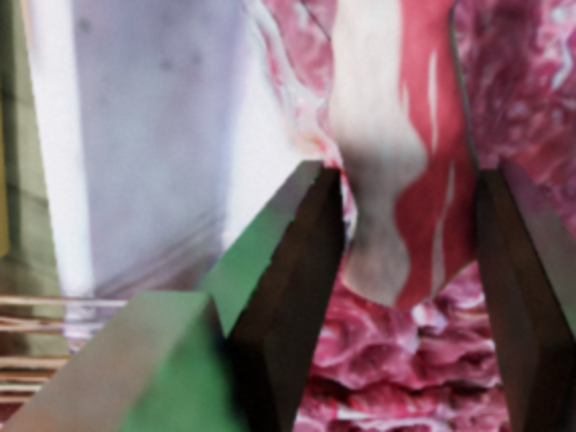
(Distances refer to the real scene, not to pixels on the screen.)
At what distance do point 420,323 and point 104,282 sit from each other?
0.113 metres

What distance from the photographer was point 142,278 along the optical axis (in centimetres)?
19.5

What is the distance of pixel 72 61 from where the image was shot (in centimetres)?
13.7

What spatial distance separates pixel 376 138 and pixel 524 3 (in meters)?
0.081

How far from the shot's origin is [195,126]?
0.601 feet

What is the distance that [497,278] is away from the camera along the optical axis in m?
0.054

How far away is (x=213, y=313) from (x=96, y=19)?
0.389 feet

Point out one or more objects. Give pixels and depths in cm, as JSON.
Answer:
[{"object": "meat slice", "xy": [390, 114], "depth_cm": 6.6}]

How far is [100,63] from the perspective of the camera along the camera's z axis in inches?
5.63

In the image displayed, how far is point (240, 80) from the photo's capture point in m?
0.188

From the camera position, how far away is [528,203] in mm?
57

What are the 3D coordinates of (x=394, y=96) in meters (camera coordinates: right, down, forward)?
(0.016, -0.016, 0.065)

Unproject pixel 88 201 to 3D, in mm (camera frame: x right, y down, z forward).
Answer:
(-55, -2, 159)

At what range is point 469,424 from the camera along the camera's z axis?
0.589 ft

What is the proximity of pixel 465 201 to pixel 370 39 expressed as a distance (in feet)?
0.089
